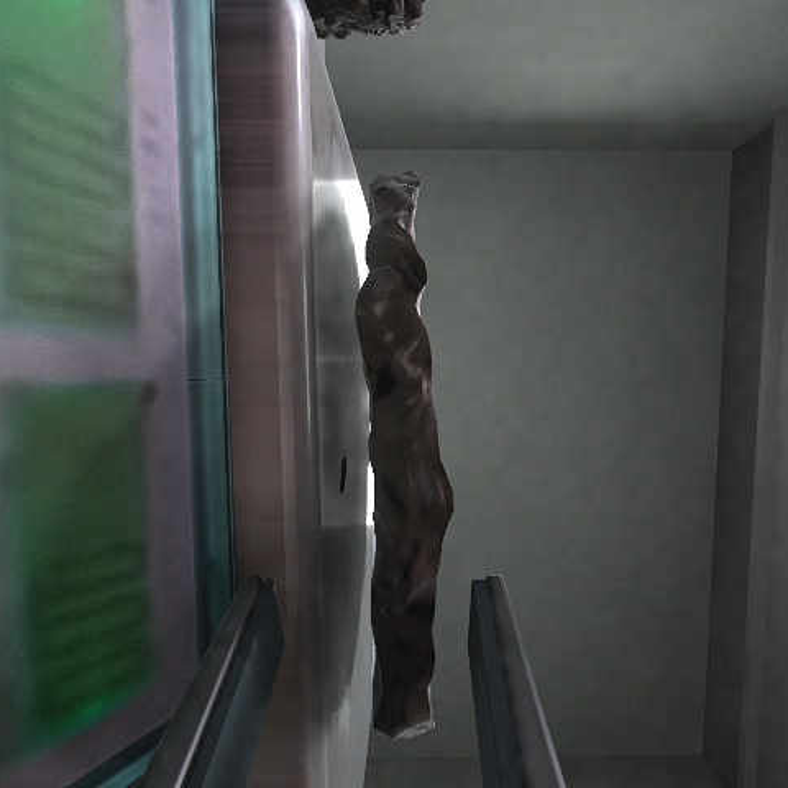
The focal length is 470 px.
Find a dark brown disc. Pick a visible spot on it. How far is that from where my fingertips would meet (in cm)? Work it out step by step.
Where the fingertips would meet: pixel (375, 613), depth ≈ 10.7 cm
Dark brown disc: pixel (412, 499), depth ≈ 9.0 cm
Ahead = object depth - fingertip depth = 9.0 - 10.7 = -1.7 cm
Right of the fingertips ≈ 0.9 cm
Down from the fingertips ≈ -3.0 cm
Total distance = sqrt(ahead^2 + right^2 + down^2) = sqrt((-1.7)^2 + 0.9^2 + (-3.0)^2) = 3.6 cm
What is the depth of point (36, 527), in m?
0.089
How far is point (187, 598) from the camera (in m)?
0.115
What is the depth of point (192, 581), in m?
0.116
